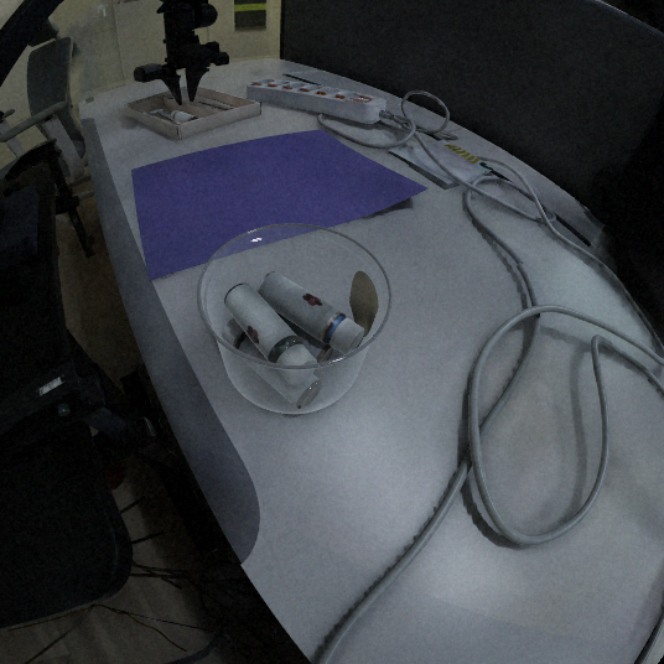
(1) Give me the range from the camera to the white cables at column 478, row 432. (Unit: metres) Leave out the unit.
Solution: 0.215
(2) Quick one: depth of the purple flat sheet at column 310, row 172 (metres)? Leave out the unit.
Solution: 0.414
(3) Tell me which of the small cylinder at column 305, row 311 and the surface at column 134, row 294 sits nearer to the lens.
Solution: small cylinder at column 305, row 311
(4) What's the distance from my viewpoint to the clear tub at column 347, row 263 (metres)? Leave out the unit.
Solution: 0.234
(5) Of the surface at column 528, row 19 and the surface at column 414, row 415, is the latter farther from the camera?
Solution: No
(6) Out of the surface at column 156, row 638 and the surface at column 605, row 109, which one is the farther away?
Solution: surface at column 156, row 638
